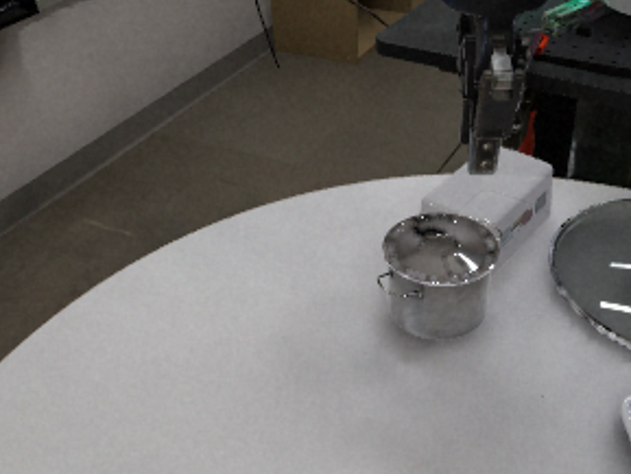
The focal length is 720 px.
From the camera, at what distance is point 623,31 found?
2.862 feet

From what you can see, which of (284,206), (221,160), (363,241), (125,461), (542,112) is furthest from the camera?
(221,160)

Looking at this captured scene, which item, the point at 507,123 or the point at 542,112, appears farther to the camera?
the point at 542,112

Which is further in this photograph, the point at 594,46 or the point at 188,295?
the point at 594,46

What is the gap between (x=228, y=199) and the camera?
6.968 ft

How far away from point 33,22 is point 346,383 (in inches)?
67.28

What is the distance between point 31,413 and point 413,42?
598mm

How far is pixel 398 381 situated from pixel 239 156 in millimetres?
1802

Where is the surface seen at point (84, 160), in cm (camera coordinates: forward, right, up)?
(224.0, -70.4, 23.4)

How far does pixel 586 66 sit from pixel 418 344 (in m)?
0.411

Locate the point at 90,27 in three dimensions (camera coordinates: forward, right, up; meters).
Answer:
(2.126, -0.653, 0.611)

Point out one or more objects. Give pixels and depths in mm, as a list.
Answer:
- tall small steel pot (411, 311): 613 mm

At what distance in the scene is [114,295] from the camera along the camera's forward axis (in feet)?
2.293

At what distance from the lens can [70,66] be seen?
6.890 ft

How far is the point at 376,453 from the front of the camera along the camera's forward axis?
1.756ft

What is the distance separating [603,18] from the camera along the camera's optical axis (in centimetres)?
91.0

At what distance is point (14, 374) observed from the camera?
62.6 cm

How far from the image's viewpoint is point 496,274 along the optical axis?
68.7 cm
